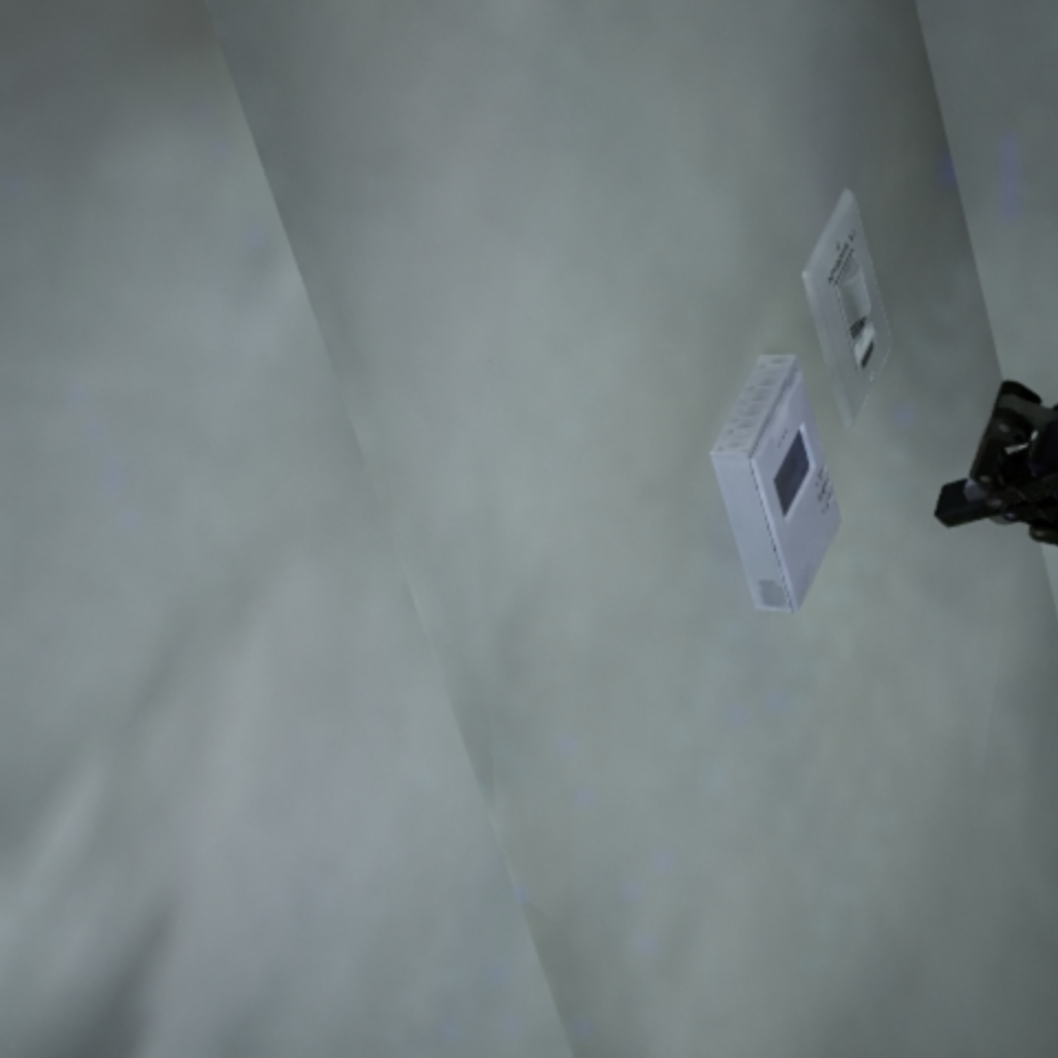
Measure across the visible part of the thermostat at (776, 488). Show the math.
True size ≈ 12.6 cm
Endpoints: (747, 379), (806, 596)
Size in pixels = √((806 - 747)² + (596 - 379)²) = 225 px
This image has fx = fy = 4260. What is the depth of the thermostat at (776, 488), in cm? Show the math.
Distance from the camera = focal length · true size / size in pixels = 4260 · 12.6 / 225 = 238.6 cm
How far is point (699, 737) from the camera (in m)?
2.276
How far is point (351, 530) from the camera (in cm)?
186.0
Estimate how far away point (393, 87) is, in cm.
191.2
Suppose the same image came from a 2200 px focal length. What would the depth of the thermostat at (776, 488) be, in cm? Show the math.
Distance from the camera = focal length · true size / size in pixels = 2200 · 12.6 / 225 = 123.2 cm
